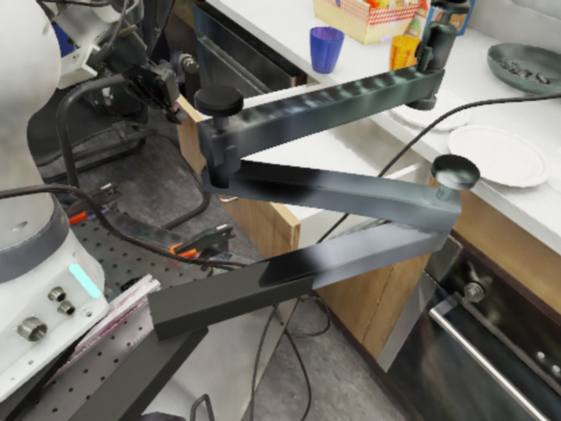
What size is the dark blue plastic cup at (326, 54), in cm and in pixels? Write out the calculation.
Physical span ≈ 10.3 cm
Opposite edges: (326, 27), (326, 73)
Apparent span = 73 − 27 = 46 px
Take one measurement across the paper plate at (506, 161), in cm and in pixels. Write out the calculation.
Physical span ≈ 18.0 cm
Opposite edges: (447, 138), (551, 173)
Apparent span = √((551 − 447)² + (173 − 138)²) = 110 px
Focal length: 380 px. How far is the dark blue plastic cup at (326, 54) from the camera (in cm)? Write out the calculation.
Distance = focal length × physical span / apparent span = 380 × 10.3 / 46 = 85.1 cm
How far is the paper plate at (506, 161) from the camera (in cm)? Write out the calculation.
Distance = focal length × physical span / apparent span = 380 × 18.0 / 110 = 62.2 cm
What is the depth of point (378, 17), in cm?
96.4
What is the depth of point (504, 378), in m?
0.726
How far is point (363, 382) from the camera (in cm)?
129.6
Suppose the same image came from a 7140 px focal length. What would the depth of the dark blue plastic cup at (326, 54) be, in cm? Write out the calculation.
Distance = focal length × physical span / apparent span = 7140 × 10.3 / 46 = 1598.7 cm
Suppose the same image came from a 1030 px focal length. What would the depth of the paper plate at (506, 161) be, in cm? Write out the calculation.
Distance = focal length × physical span / apparent span = 1030 × 18.0 / 110 = 168.5 cm
